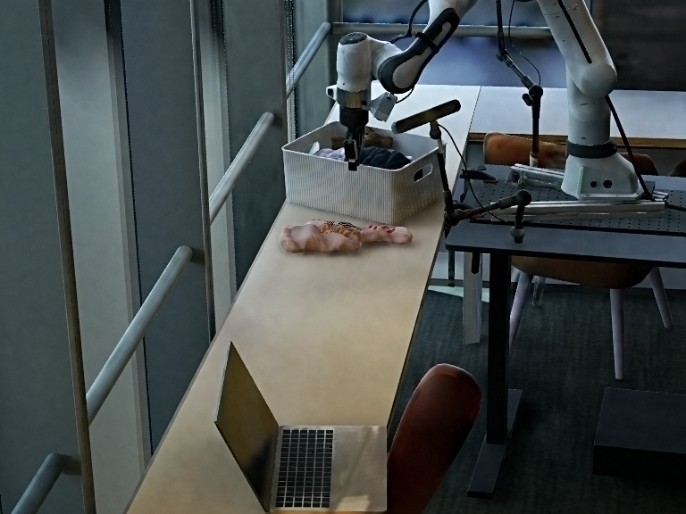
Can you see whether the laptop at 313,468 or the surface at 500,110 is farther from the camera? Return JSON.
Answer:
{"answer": "surface at 500,110"}
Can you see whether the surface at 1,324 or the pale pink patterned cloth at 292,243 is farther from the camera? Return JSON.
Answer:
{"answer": "pale pink patterned cloth at 292,243"}
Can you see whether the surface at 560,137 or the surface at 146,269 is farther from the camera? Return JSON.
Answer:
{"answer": "surface at 560,137"}
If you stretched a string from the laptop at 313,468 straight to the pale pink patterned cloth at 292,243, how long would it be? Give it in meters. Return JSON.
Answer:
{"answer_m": 1.1}
